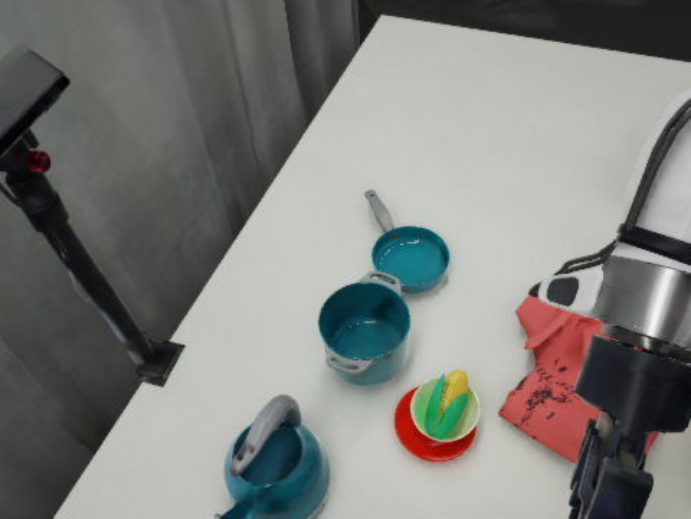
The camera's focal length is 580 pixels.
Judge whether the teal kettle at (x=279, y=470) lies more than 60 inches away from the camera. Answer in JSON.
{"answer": false}

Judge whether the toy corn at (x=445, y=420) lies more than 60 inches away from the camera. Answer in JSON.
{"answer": false}

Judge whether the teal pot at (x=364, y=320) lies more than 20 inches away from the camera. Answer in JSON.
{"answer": true}

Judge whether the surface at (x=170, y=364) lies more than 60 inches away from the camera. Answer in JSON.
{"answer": false}

